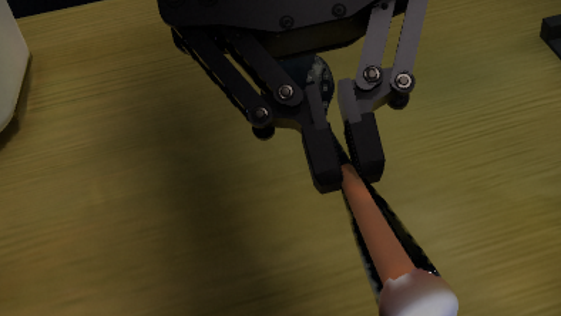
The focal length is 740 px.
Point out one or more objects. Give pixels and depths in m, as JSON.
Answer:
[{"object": "utensil", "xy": [417, 313], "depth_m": 0.142}]

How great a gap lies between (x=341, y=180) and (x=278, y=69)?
39 millimetres

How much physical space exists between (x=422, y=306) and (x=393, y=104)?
0.350 feet

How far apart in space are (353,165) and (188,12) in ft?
0.228

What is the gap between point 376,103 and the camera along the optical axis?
23.0 cm

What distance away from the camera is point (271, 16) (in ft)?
0.744

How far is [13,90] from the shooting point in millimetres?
520

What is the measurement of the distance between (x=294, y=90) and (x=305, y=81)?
0.271ft

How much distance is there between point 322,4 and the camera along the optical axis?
227 millimetres

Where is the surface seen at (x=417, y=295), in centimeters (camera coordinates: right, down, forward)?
(2.8, 2.8, 14.7)

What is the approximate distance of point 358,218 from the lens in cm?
19.7

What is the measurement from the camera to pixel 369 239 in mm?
181

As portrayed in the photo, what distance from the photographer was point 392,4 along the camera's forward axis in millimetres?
230

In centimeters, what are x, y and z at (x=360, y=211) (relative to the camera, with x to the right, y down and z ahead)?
(2.2, 1.4, 19.8)

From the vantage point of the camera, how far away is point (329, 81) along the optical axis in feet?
0.952
